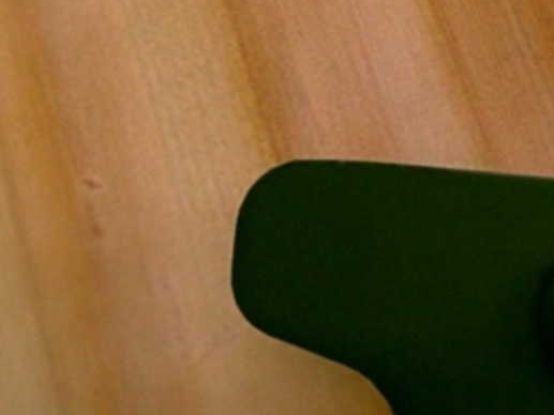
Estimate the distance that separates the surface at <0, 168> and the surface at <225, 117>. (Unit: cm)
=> Just about 6.5 cm.
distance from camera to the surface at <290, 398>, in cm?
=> The depth is 19.9 cm.
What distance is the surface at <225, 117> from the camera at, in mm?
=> Depth: 213 mm.
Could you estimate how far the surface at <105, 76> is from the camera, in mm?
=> Close to 219 mm.
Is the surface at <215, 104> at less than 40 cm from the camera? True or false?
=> True
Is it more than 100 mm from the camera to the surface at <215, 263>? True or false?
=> True
